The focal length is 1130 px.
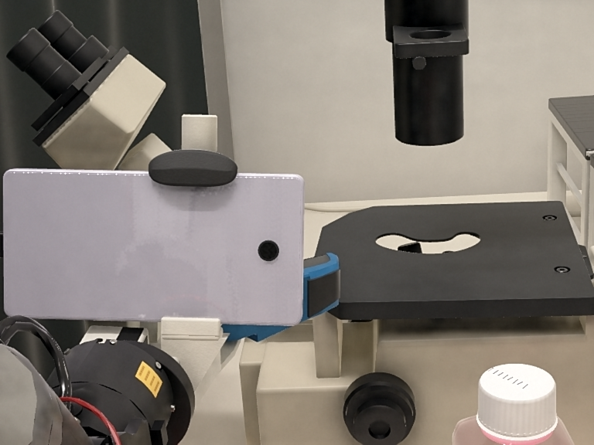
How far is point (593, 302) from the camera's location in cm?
69.5

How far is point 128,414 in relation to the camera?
0.46m

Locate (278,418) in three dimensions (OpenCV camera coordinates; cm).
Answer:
(-1.2, 13.0, 75.0)

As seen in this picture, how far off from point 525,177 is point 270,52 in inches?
13.31

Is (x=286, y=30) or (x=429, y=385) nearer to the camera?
(x=429, y=385)

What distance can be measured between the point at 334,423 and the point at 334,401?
0.02 meters

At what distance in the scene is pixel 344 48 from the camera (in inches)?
51.15

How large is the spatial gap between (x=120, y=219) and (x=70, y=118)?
19.6 cm

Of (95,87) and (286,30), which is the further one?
(286,30)

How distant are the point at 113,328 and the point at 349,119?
32.32 inches

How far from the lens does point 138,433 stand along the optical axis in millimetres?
451

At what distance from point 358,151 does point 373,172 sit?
0.107 ft

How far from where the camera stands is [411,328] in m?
0.74

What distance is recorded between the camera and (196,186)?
1.713ft

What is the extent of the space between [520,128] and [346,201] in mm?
223

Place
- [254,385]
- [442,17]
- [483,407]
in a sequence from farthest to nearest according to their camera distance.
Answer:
[254,385] > [442,17] > [483,407]

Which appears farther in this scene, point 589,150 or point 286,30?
point 286,30

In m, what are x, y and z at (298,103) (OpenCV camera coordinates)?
(0.001, -0.140, 1.325)

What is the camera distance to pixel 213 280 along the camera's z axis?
0.53 metres

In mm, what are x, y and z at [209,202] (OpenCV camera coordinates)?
(-41, -10, 526)

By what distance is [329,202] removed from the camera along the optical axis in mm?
1369

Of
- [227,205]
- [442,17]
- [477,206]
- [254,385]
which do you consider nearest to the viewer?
[227,205]

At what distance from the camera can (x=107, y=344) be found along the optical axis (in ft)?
1.64
